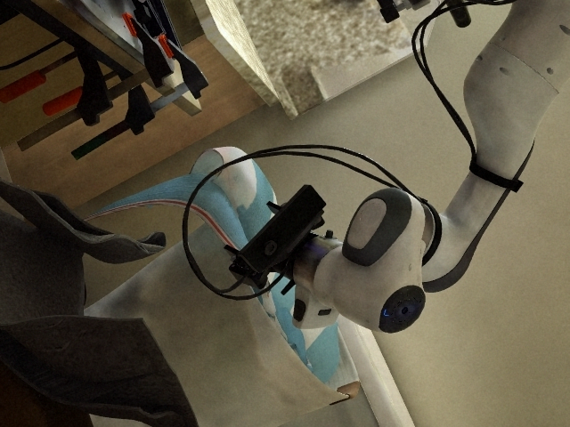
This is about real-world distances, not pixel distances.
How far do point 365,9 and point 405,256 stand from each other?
131.5 centimetres

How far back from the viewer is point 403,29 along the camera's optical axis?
7.707 feet

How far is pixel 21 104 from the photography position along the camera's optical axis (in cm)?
218.8

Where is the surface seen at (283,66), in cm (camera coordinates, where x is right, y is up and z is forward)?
(-0.3, 36.8, 242.6)

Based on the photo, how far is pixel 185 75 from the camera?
151.8 centimetres

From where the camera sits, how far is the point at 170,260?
1.605 metres

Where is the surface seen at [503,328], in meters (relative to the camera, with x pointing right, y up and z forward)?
(0.475, -0.251, 2.114)

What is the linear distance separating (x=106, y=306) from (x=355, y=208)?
833mm

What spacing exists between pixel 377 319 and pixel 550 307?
1.013 meters

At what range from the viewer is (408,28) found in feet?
7.697

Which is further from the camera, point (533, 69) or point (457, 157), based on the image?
point (457, 157)

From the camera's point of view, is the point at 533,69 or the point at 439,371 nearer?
the point at 533,69

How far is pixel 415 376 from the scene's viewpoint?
2147 mm

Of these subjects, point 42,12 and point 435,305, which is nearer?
point 42,12

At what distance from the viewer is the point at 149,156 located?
243.6 cm

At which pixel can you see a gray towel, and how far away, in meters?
[112, 350], 0.821 meters

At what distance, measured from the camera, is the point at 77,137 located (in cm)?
222.3

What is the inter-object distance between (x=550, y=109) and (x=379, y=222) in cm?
112.8
